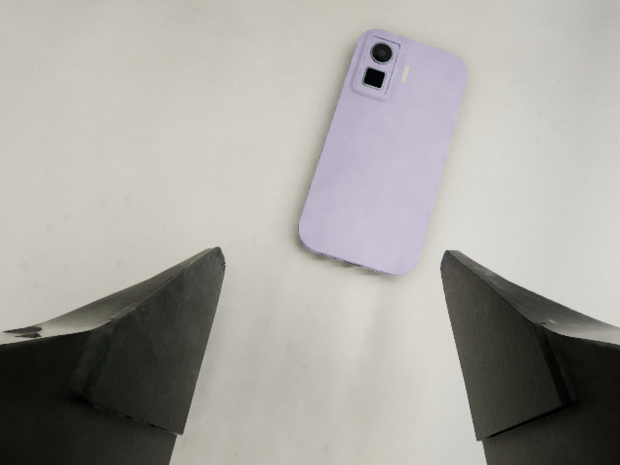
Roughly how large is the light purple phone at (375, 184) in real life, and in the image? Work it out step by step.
Real size ≈ 15.2 cm
Edges: (351, 264), (420, 42)
Size in the image = √((420 - 351)² + (264 - 42)²) = 232 px
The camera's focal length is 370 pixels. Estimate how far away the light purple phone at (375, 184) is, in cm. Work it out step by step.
Depth = focal length × real size / size in the image = 370 × 15.2 / 232 = 24.2 cm
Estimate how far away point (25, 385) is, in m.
0.061
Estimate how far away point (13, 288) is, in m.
0.213
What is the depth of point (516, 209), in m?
0.245
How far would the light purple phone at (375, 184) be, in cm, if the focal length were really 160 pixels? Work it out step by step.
Depth = focal length × real size / size in the image = 160 × 15.2 / 232 = 10.5 cm
